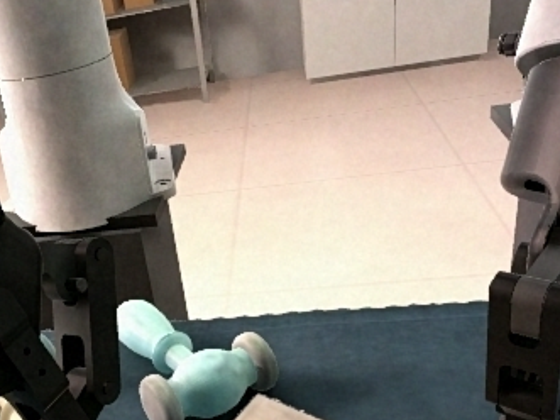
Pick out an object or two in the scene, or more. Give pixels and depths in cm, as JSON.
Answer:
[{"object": "mint green toy hammer", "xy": [195, 380], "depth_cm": 35.4}]

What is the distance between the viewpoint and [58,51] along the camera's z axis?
1.902ft

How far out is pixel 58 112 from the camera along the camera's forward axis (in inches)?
23.43

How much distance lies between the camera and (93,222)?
62.5 centimetres

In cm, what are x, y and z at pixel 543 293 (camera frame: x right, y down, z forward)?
(8.3, 2.9, 23.8)

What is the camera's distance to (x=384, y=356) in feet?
1.36

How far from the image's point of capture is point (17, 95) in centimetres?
59.3

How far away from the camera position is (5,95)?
60.3 centimetres

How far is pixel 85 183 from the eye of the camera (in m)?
0.62

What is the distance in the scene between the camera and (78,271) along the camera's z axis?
228 mm
